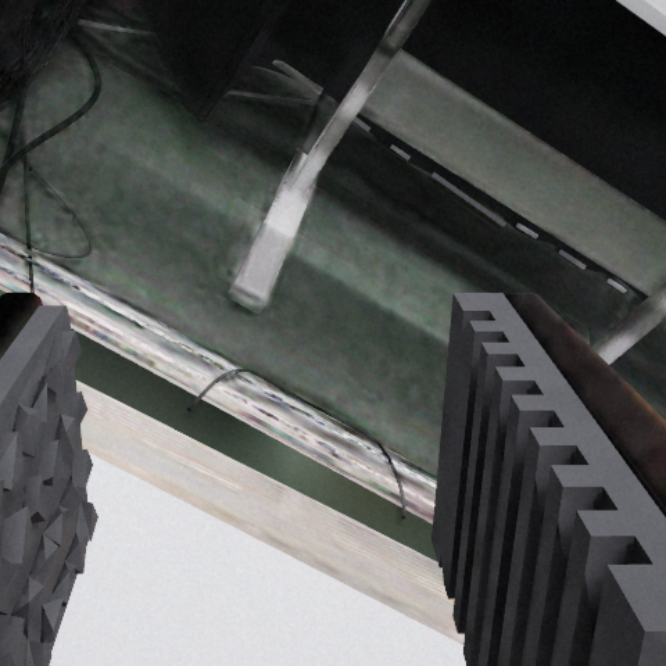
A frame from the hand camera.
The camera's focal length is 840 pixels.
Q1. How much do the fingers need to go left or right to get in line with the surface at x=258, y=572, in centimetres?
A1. Left 0.9 cm.

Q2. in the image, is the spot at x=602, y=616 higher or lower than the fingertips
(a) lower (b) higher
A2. (a)

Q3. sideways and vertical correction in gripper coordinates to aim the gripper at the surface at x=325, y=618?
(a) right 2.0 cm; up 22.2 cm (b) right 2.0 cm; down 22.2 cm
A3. (b)

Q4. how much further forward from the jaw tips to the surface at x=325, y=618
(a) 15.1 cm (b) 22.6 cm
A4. (b)

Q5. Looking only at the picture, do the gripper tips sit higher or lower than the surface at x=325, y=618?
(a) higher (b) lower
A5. (a)

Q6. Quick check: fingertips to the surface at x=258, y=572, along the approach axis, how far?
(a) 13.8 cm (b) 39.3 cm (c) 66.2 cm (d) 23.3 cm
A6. (d)

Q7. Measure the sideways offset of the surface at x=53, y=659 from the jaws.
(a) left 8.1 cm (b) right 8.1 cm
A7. (a)

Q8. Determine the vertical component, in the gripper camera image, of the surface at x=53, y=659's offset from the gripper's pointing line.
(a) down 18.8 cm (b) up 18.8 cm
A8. (a)

